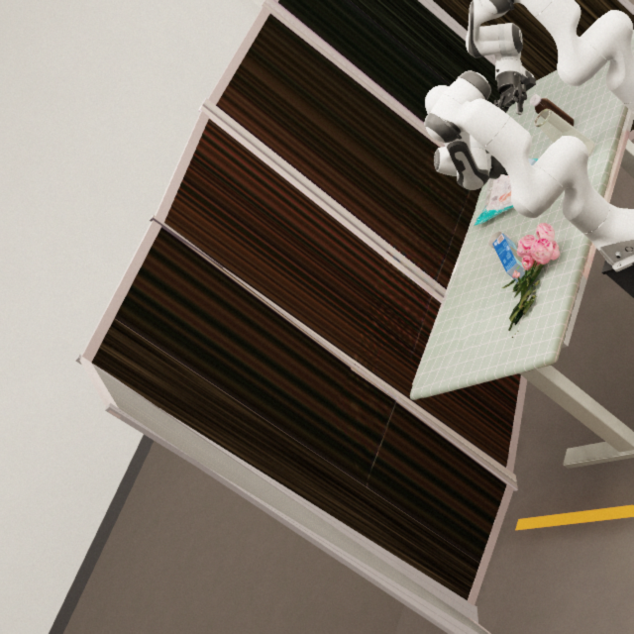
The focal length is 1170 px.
Estimate the real-world distance between pixel (592, 171) and pixel (568, 11).
A. 0.28 meters
B. 0.57 meters

B

What is the distance between the camera and pixel (568, 11)?
A. 15.61 meters
B. 3.41 meters
C. 7.30 meters
D. 1.59 meters

B

Range to the pink roses @ (546, 245)?
A. 3.59 meters
B. 6.98 meters

A

Depth to pixel (509, 56), please.
A. 34.74 meters
B. 3.92 meters
C. 16.79 meters
D. 8.12 meters

B

